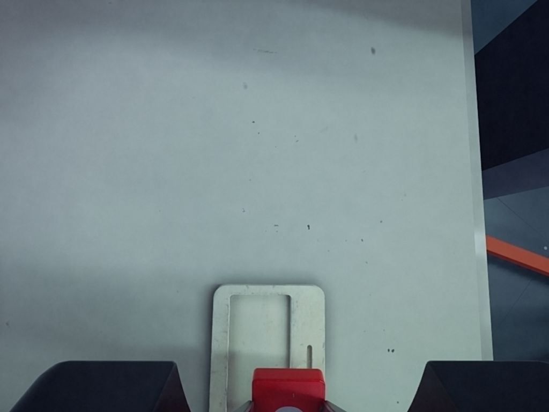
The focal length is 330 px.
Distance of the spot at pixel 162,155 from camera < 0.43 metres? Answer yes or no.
yes
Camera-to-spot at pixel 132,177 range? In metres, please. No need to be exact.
0.19
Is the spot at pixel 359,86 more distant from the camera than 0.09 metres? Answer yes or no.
yes
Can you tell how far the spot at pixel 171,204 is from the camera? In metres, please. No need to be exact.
0.19
